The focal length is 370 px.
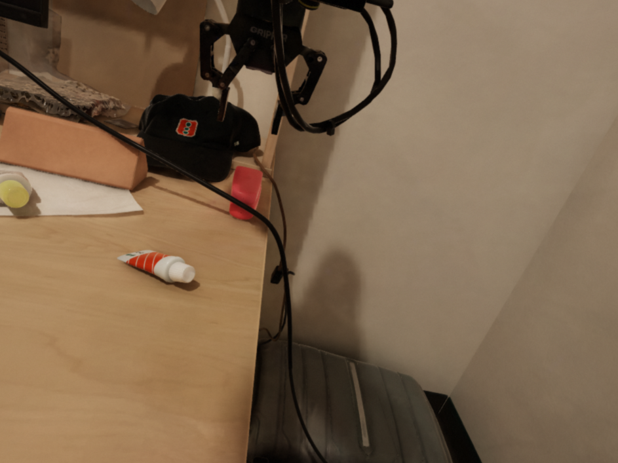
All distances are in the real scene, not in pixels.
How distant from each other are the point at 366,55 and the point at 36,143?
26.14 inches

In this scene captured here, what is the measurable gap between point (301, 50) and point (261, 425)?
2.594 feet

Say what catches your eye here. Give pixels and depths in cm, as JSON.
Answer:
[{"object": "terracotta-orange elongated block", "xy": [94, 157], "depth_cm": 44.6}]

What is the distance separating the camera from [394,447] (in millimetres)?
914

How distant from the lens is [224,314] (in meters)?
0.312

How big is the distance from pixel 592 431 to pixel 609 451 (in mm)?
42

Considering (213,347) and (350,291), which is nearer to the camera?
(213,347)

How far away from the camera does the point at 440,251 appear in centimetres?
104.9

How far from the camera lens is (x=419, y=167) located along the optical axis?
93.9cm

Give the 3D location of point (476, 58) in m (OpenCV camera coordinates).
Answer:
(0.369, -0.385, 0.837)

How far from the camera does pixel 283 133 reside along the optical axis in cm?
87.9

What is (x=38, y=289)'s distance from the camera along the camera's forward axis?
274 millimetres

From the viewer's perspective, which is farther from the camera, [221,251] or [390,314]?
[390,314]

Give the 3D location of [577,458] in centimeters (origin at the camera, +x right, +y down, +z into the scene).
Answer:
(56.0, 47.4, 84.4)

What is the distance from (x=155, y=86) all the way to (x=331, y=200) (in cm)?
50.0

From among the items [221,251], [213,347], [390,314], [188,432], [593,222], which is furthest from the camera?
[390,314]

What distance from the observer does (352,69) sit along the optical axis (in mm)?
827

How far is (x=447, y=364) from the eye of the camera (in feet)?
4.047
